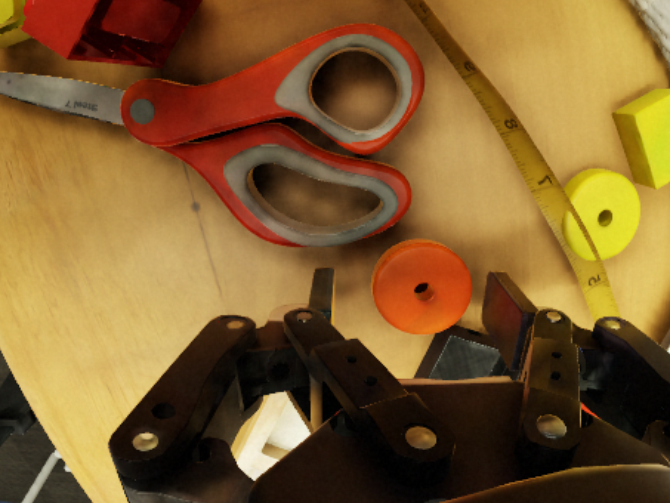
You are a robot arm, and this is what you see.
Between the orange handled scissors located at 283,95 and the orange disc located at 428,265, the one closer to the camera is the orange handled scissors.
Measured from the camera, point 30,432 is 1376mm away.
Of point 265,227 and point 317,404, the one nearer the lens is point 317,404.
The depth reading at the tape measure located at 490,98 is 145mm.
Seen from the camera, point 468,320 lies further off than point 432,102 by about 29mm.
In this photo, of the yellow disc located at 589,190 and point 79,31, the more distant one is the yellow disc located at 589,190.
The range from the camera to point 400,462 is 67mm.
